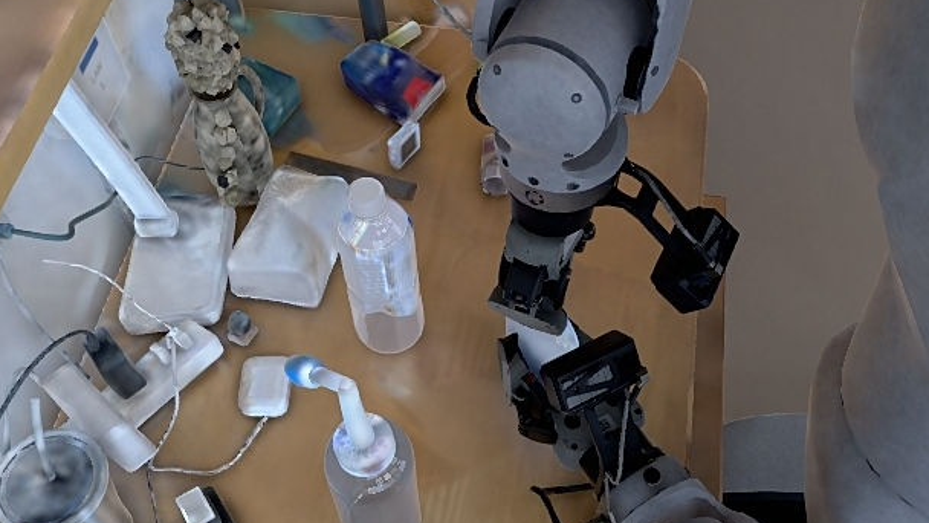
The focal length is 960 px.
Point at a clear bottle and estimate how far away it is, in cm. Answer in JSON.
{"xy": [393, 294], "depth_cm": 81.4}
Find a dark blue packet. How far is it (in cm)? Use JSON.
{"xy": [364, 69], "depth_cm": 105.9}
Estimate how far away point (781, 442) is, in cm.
128.8
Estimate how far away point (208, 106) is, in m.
0.88
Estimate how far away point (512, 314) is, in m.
0.70
